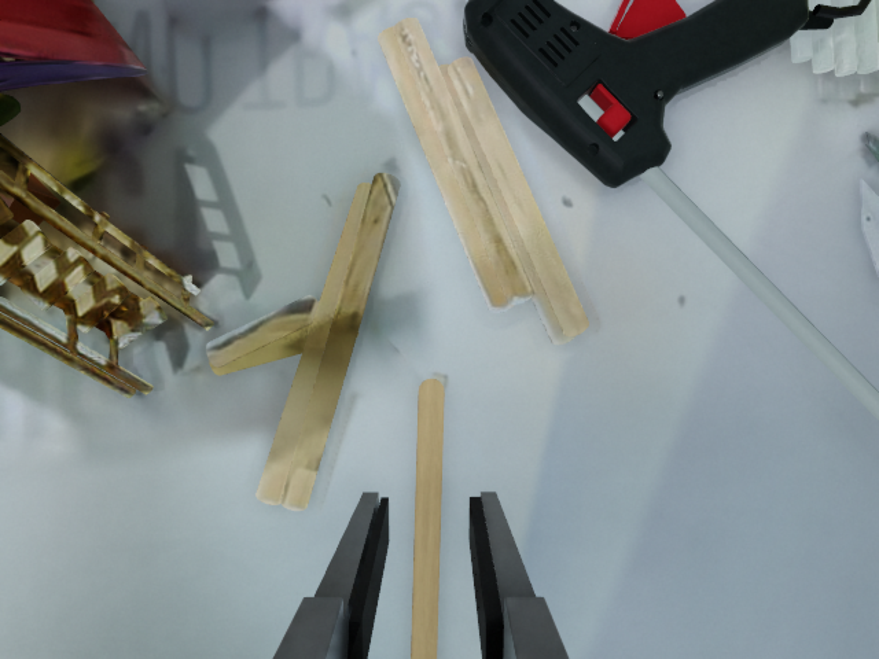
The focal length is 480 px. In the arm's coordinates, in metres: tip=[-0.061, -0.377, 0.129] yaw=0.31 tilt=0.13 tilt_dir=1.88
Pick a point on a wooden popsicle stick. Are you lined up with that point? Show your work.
Wooden popsicle stick: pixel (427, 518)
Going straight down, the gripper lands at: (433, 450)
Offset right in the picture ≈ -0.002 m
Offset up in the picture ≈ -0.028 m
Picture right, in the arm's axes = (cos(yaw), sin(yaw)) = (cos(0.31), sin(0.31)) = (0.952, 0.305)
Picture up, in the arm's axes = (-sin(yaw), cos(yaw)) = (-0.305, 0.952)
Move = offset right × picture right + offset up × picture up = -0.002 × (0.952, 0.305) + (-0.028) × (-0.305, 0.952) = (0.007, -0.027) m
New position = tip + move = (-0.061, -0.377) + (0.007, -0.027) = (-0.054, -0.404) m
Distance to move = √(0.007² + (-0.027)²) = 0.028 m
Lined up (within 0.02 m)? 0.028 ≥ 0.02, so no
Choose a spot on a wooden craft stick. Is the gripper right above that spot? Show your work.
Wooden craft stick: pixel (272, 330)
Going straight down, the gripper lands at: (433, 450)
Offset right in the picture ≈ -0.065 m
Offset up in the picture ≈ 0.049 m
Picture right, in the arm's axes = (cos(yaw), sin(yaw)) = (cos(0.31), sin(0.31)) = (0.952, 0.305)
Picture up, in the arm's axes = (-sin(yaw), cos(yaw)) = (-0.305, 0.952)
Move = offset right × picture right + offset up × picture up = -0.065 × (0.952, 0.305) + 0.049 × (-0.305, 0.952) = (-0.077, 0.027) m
New position = tip + move = (-0.061, -0.377) + (-0.077, 0.027) = (-0.138, -0.350) m
Distance to move = √((-0.077)² + 0.027²) = 0.082 m
Lined up (within 0.02 m)? 0.082 ≥ 0.02, so no
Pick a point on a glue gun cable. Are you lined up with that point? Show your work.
Glue gun cable: pixel (835, 14)
Going straight down, the gripper lands at: (433, 450)
Offset right in the picture ≈ 0.149 m
Offset up in the picture ≈ 0.167 m
Picture right, in the arm's axes = (cos(yaw), sin(yaw)) = (cos(0.31), sin(0.31)) = (0.952, 0.305)
Picture up, in the arm's axes = (-sin(yaw), cos(yaw)) = (-0.305, 0.952)
Move = offset right × picture right + offset up × picture up = 0.149 × (0.952, 0.305) + 0.167 × (-0.305, 0.952) = (0.091, 0.204) m
New position = tip + move = (-0.061, -0.377) + (0.091, 0.204) = (0.030, -0.173) m
Distance to move = √(0.091² + 0.204²) = 0.223 m
Lined up (within 0.02 m)? 0.223 ≥ 0.02, so no
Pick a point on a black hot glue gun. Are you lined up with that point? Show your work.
Black hot glue gun: pixel (618, 122)
Going straight down, the gripper lands at: (433, 450)
Offset right in the picture ≈ 0.069 m
Offset up in the picture ≈ 0.127 m
Picture right, in the arm's axes = (cos(yaw), sin(yaw)) = (cos(0.31), sin(0.31)) = (0.952, 0.305)
Picture up, in the arm's axes = (-sin(yaw), cos(yaw)) = (-0.305, 0.952)
Move = offset right × picture right + offset up × picture up = 0.069 × (0.952, 0.305) + 0.127 × (-0.305, 0.952) = (0.027, 0.142) m
New position = tip + move = (-0.061, -0.377) + (0.027, 0.142) = (-0.034, -0.235) m
Distance to move = √(0.027² + 0.142²) = 0.145 m
Lined up (within 0.02 m)? 0.145 ≥ 0.02, so no
